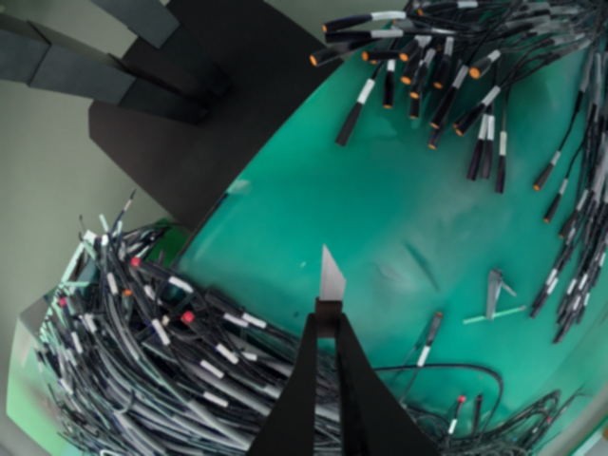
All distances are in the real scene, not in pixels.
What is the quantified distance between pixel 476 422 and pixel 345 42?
0.501 m

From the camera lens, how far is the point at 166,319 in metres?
0.188

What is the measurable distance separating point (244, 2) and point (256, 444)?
2.719ft

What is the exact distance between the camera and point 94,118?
0.598 meters

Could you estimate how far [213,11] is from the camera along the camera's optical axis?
54.8cm

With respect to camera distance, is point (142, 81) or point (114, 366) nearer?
point (114, 366)

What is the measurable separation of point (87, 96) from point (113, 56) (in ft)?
0.348

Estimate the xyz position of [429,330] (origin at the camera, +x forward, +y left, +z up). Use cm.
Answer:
(22.7, -11.7, -9.5)

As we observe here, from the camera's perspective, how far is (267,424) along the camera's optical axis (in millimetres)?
61

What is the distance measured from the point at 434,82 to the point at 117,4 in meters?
0.295

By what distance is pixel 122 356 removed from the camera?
0.205m

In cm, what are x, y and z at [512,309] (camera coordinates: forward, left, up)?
(23.8, -23.4, -9.1)

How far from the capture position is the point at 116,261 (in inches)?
7.50

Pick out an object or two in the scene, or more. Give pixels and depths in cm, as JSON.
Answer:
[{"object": "black cable connector", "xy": [542, 180], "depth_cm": 19.2}]

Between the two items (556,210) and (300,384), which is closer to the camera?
(300,384)

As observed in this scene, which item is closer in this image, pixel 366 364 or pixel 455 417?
pixel 366 364

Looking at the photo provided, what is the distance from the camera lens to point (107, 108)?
59.6 centimetres

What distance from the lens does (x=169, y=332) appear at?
0.198m
